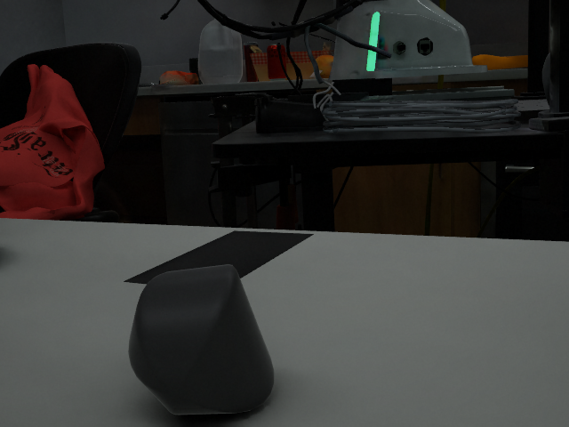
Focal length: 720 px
Query: Which has more distance from the camera: the coral-red sweatshirt at (32, 159) or the grey toy at (186, 340)?
Result: the coral-red sweatshirt
Query: Which has more distance from the camera: the surface at (552, 166) or the surface at (228, 293)?
Result: the surface at (552, 166)
Query: Which has more distance from the camera: the surface at (547, 354) or the surface at (404, 15)?
Result: the surface at (404, 15)
Query: Which has more distance from the camera: the surface at (310, 341) or the surface at (410, 400)?
Result: the surface at (310, 341)
Query: How much distance separates the camera from the surface at (219, 419)?
Result: 7.0 in
